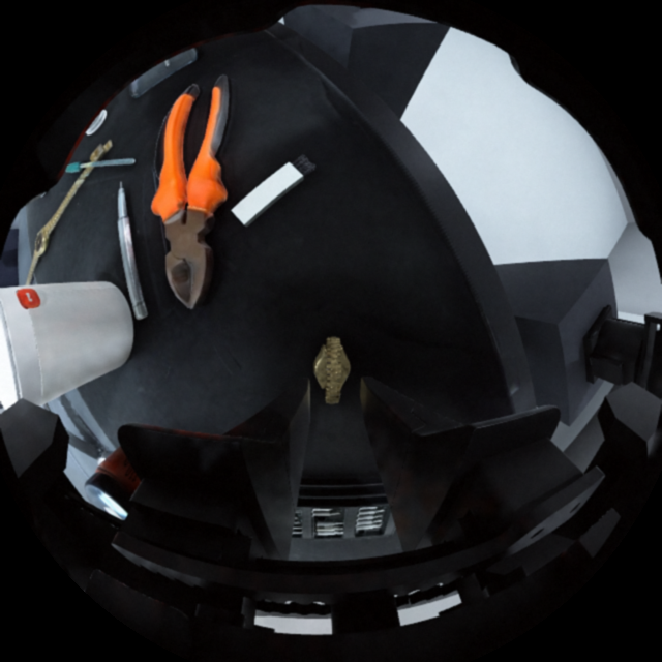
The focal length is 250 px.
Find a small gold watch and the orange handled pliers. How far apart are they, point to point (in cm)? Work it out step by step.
Small gold watch: at (329, 365), depth ≈ 11.5 cm
Orange handled pliers: at (191, 246), depth ≈ 11.3 cm
Gap in the image plane ≈ 9.6 cm
Depth gap = 11.5 - 11.3 = 0.2 cm
Distance = √(gap in the image plane² + depth gap²) = √(9.6² + 0.2²) = 9.6 cm
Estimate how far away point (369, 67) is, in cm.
16.2
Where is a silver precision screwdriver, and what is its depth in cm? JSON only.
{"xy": [123, 228], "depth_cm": 11.1}
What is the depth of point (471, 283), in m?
0.136
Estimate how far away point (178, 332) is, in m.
0.133
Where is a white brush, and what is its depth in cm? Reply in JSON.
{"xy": [260, 196], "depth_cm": 11.7}
